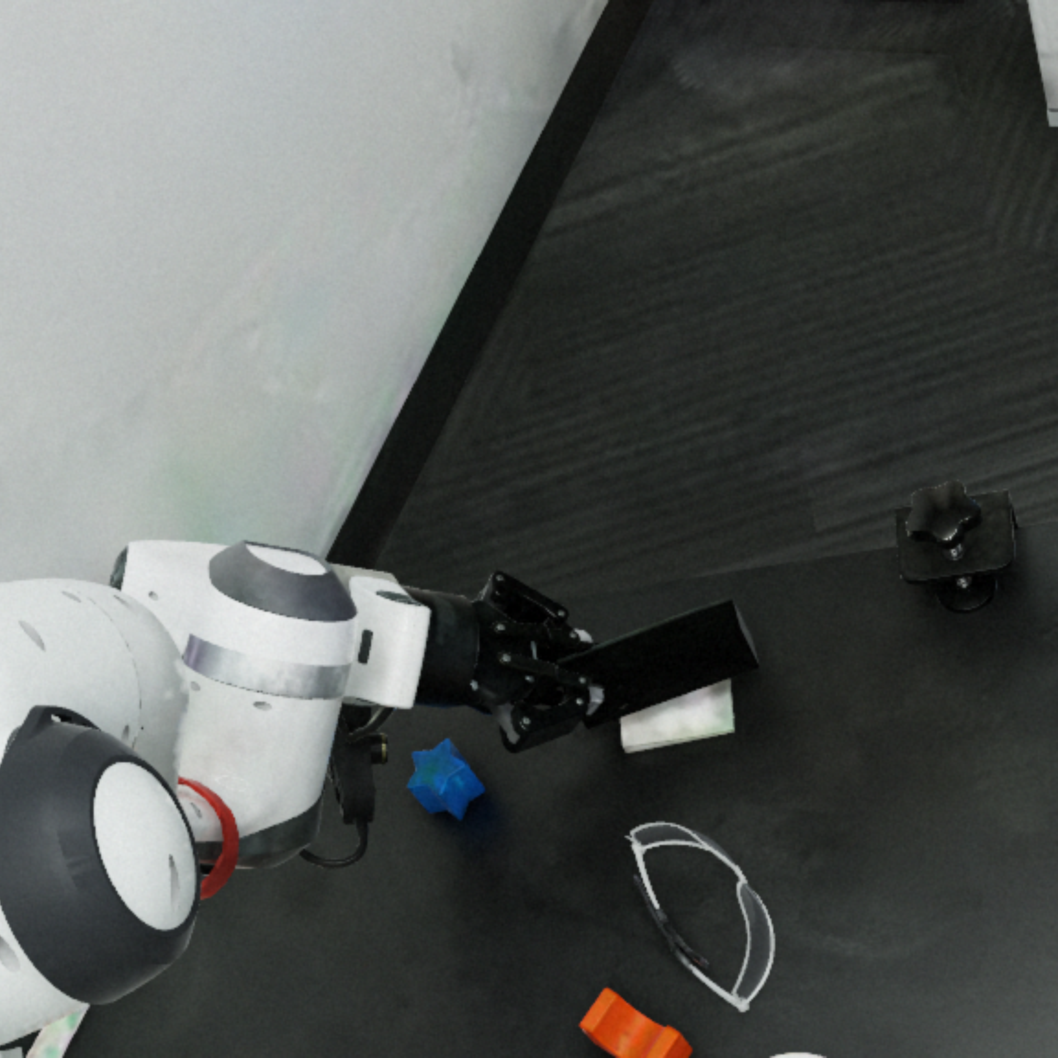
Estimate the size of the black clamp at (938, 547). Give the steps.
True span ~ 8.0 cm
Edges: (896, 547), (1015, 547)
Apparent span = 1015 - 896 = 119 px
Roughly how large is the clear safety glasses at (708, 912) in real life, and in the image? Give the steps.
True span ~ 13.4 cm
Edges: (647, 824), (760, 988)
Apparent span = sqrt((760 - 647)**2 + (988 - 824)**2) = 199 px
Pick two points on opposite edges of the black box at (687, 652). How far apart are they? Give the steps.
True span ~ 10.6 cm
Edges: (604, 682), (750, 630)
Apparent span = sqrt((750 - 604)**2 + (682 - 630)**2) = 155 px
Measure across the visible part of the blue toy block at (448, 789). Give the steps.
True span ~ 5.2 cm
Edges: (419, 751), (465, 811)
Apparent span = sqrt((465 - 419)**2 + (811 - 751)**2) = 76 px
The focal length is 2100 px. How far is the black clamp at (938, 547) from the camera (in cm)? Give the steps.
Depth = focal length * true span / apparent span = 2100 * 8.0 / 119 = 141.2 cm
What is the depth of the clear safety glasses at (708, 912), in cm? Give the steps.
Depth = focal length * true span / apparent span = 2100 * 13.4 / 199 = 141.4 cm
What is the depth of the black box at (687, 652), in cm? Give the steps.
Depth = focal length * true span / apparent span = 2100 * 10.6 / 155 = 143.6 cm
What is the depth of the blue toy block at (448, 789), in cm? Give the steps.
Depth = focal length * true span / apparent span = 2100 * 5.2 / 76 = 143.7 cm
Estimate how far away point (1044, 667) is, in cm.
137.8
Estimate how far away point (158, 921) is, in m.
0.811
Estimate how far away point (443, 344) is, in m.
2.782
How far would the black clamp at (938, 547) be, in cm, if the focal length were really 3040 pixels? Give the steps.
Depth = focal length * true span / apparent span = 3040 * 8.0 / 119 = 204.4 cm
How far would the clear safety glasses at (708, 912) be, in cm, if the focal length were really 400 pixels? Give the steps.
Depth = focal length * true span / apparent span = 400 * 13.4 / 199 = 26.9 cm
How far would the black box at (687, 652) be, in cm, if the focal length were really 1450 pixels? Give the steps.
Depth = focal length * true span / apparent span = 1450 * 10.6 / 155 = 99.2 cm
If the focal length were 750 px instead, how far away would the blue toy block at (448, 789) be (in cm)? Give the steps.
Depth = focal length * true span / apparent span = 750 * 5.2 / 76 = 51.3 cm
